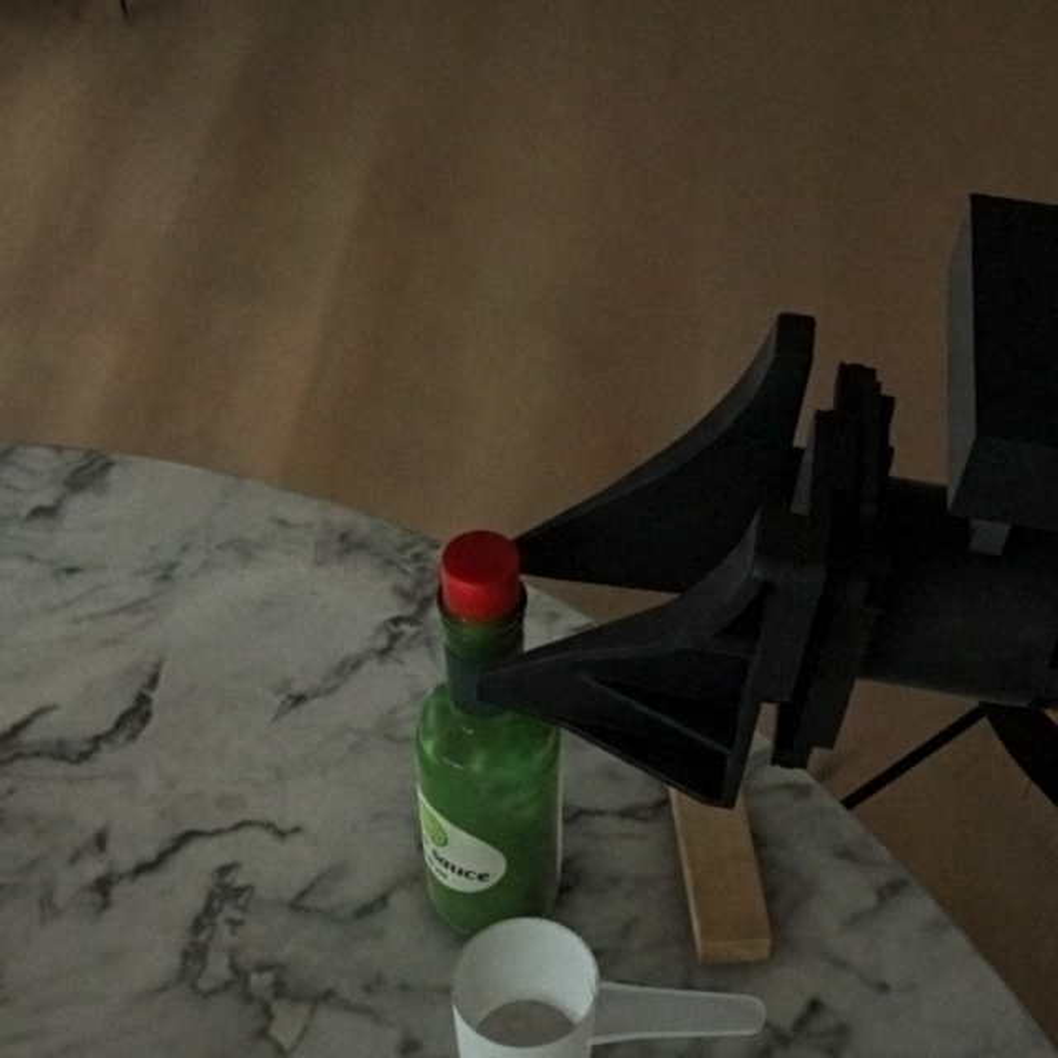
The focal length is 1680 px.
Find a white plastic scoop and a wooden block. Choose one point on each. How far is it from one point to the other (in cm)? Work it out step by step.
White plastic scoop: at (524, 1007), depth ≈ 58.2 cm
Wooden block: at (736, 880), depth ≈ 59.9 cm
Gap in the image plane ≈ 8.6 cm
Depth gap = 59.9 - 58.2 = 1.7 cm
Distance = √(gap in the image plane² + depth gap²) = √(8.6² + 1.7²) = 8.8 cm
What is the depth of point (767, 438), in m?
0.471
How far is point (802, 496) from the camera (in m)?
0.432
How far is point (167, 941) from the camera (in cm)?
60.2
